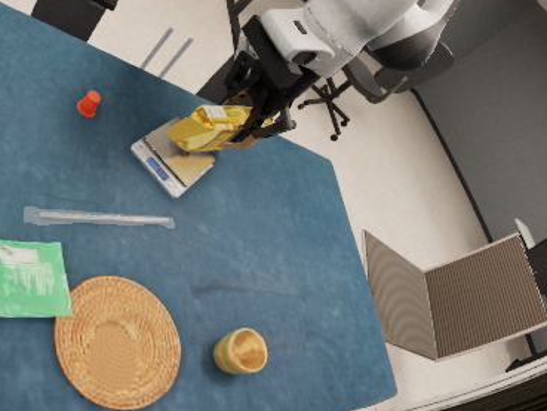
- Estimate, in the real 3D scene, the distance from the small cup near (252, 355) to the woven round coaster near (135, 350).
- 158 millimeters
- Estimate, in the real 3D scene, the distance from the office chair near (475, 304) to the spot at (340, 358).
- 1138 millimeters
- Estimate, in the real 3D scene, the distance from the golden snack package near (215, 123) to the plastic wrapped straw near (42, 215).
- 253 millimeters
- Estimate, in the real 3D scene, the distance from the green packet near (27, 279) to the spot at (294, 405).
- 397 millimeters
